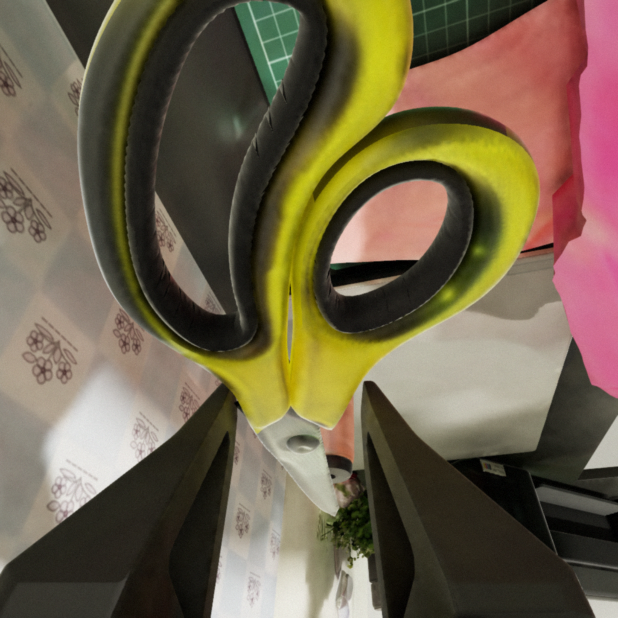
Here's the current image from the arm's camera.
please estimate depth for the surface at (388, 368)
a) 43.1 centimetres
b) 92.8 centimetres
a
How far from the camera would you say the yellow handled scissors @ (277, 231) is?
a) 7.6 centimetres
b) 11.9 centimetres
a
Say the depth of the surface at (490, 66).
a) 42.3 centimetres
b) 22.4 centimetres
b
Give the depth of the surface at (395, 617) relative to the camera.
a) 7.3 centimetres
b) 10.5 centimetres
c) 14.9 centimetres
b
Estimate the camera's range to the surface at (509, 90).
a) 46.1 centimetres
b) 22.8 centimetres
b
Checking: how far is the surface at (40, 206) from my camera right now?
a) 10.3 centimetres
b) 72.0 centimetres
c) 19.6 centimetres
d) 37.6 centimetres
c
